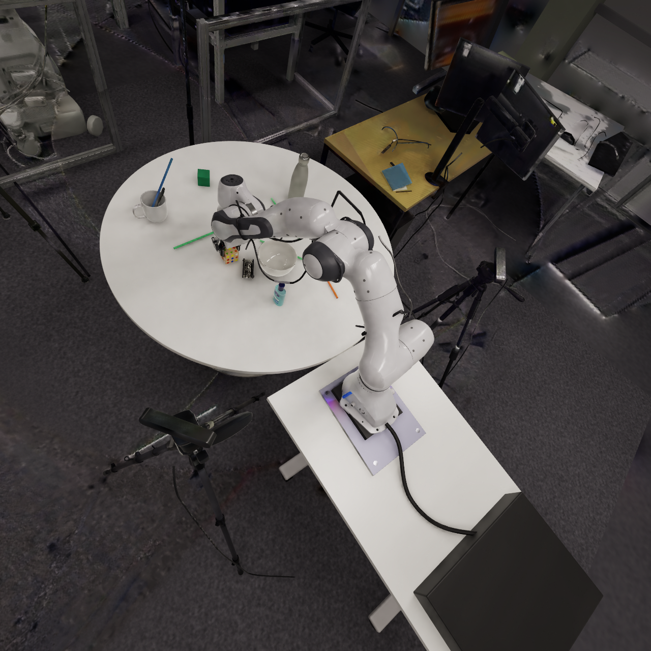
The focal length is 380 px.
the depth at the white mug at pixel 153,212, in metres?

I'd estimate 1.44 metres.

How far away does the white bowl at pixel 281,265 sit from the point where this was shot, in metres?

Approximately 1.54 metres.

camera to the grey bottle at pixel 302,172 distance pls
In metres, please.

Depth: 1.56 metres.

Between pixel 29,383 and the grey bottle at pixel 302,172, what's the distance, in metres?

Best guess: 1.60 metres.

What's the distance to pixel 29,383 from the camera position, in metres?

Somewhere near 1.79 metres.

